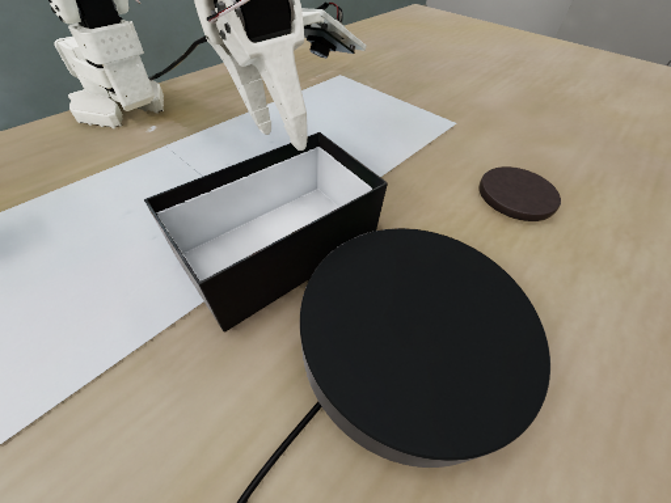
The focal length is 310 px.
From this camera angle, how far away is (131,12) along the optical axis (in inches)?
39.50

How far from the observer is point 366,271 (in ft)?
0.690

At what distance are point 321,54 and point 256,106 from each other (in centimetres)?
6.6

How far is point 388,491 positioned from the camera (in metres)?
0.165

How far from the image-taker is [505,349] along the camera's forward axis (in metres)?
0.179

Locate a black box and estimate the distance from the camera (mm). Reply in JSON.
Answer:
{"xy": [257, 235], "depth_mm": 270}

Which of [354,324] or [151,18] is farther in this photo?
[151,18]

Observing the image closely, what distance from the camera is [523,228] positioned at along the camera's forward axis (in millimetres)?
296

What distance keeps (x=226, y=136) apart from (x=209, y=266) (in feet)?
0.652

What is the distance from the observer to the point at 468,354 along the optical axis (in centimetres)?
17.6

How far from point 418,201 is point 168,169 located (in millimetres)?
264

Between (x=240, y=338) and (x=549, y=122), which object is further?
(x=549, y=122)

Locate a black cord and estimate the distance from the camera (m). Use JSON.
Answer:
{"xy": [285, 447], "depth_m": 0.173}

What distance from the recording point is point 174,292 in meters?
0.236

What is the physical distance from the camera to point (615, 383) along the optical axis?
0.677ft

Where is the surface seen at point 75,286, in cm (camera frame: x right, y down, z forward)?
(-19.7, 2.6, 23.6)

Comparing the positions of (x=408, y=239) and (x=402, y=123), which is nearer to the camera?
(x=408, y=239)

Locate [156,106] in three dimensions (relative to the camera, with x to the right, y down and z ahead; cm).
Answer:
(-23.2, -18.7, 40.4)

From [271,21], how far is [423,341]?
20.6 centimetres
